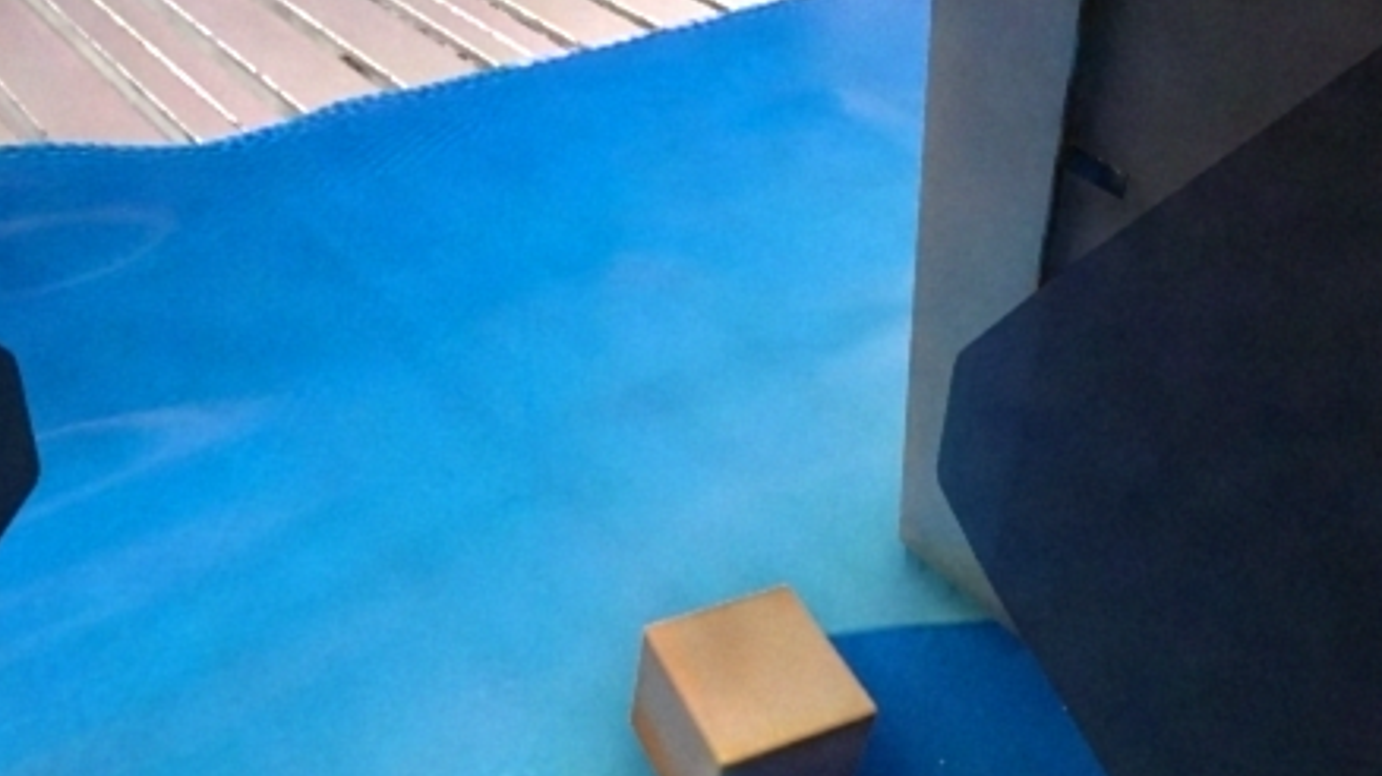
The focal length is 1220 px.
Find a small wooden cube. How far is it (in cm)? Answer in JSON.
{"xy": [730, 730], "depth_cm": 19.8}
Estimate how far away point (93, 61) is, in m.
0.478
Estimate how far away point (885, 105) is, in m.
0.454
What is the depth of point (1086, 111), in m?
0.166
